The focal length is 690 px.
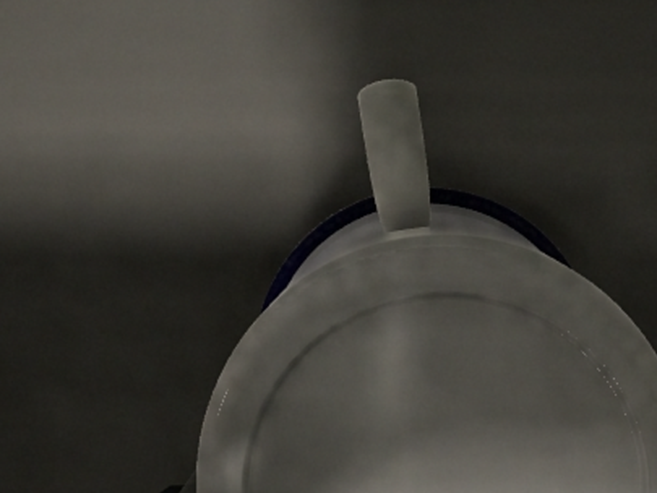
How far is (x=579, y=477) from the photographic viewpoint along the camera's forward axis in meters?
0.108

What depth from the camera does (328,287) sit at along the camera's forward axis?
4.25 inches

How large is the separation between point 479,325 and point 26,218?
16.3 cm

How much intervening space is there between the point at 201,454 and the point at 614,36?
0.159 m

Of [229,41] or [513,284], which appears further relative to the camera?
[229,41]

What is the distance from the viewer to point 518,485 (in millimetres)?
109

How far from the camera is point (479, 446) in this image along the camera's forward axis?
109 millimetres

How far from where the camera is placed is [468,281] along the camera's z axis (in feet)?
0.345

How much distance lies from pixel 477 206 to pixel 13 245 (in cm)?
14.2

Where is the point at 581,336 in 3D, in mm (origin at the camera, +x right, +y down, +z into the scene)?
(39, 14, 104)

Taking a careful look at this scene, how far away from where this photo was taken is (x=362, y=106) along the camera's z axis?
0.135 meters

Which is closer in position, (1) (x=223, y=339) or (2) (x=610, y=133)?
(2) (x=610, y=133)

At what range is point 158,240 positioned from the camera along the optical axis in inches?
8.52

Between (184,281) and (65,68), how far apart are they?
7.3 cm

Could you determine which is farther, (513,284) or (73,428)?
(73,428)

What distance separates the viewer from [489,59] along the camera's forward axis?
7.75 inches

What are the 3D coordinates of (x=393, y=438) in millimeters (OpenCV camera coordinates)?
(10, 30, 110)
